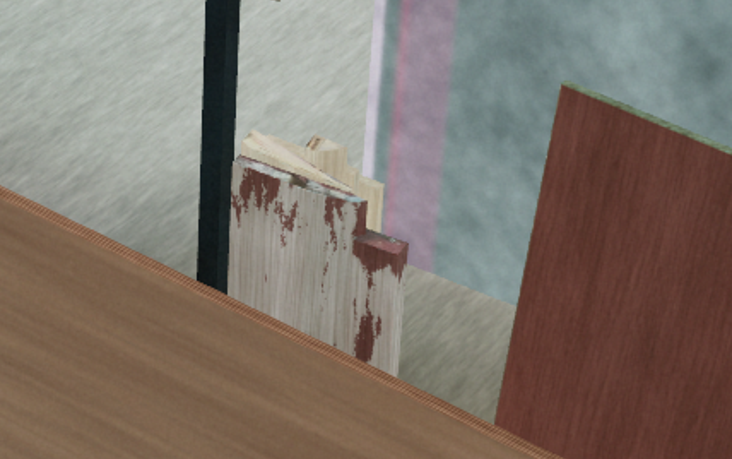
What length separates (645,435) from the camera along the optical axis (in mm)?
3791

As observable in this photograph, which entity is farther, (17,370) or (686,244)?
(686,244)

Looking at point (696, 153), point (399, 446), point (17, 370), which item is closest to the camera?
point (399, 446)

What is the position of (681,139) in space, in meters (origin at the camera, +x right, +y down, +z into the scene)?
(0.415, -0.118, 3.602)

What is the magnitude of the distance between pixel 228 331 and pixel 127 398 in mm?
200

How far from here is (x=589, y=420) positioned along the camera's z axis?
3.838m

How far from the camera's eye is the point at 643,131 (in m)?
3.631

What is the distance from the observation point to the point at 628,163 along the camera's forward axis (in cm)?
366.2

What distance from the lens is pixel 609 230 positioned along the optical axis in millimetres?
3714

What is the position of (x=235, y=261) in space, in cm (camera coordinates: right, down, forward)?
(-21.2, 5.1, 444.2)

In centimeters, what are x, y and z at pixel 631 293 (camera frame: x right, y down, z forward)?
(36.2, 8.7, 372.7)

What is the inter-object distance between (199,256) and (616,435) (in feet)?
4.057

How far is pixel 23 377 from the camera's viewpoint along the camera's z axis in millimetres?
2885

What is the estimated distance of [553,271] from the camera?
3790 millimetres

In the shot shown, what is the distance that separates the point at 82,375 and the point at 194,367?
169mm

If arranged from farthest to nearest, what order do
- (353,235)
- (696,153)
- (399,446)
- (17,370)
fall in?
(353,235)
(696,153)
(17,370)
(399,446)

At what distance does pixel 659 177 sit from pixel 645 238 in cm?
9.4

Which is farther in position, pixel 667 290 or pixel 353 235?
pixel 353 235

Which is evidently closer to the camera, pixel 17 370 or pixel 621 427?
pixel 17 370

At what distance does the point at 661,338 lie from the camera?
3724 mm

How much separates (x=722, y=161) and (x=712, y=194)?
0.165 feet

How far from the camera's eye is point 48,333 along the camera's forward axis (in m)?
2.819

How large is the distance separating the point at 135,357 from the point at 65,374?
0.389 ft
